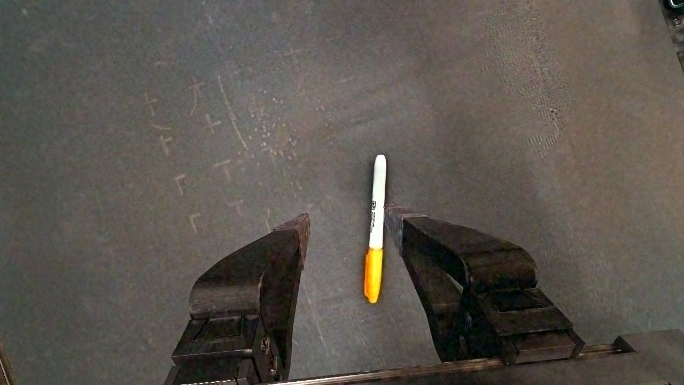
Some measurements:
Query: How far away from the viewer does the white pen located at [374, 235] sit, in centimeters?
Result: Its depth is about 23.5 centimeters.
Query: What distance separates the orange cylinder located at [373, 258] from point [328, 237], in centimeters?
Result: That's roughly 4.8 centimeters.
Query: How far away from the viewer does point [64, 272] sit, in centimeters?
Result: Somewhere near 27.2 centimeters.
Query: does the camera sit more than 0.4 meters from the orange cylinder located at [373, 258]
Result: no
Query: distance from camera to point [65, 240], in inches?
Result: It's 10.6 inches away.
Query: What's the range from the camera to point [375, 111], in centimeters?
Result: 24.2 centimeters or so.
